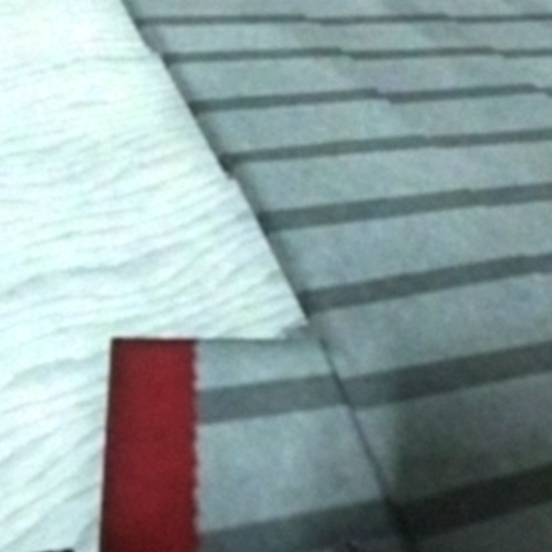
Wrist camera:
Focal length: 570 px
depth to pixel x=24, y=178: 14.1 cm
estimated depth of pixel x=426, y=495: 11.3 cm
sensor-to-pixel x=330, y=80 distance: 20.3 cm
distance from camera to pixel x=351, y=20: 23.8 cm
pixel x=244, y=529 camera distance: 9.8 cm
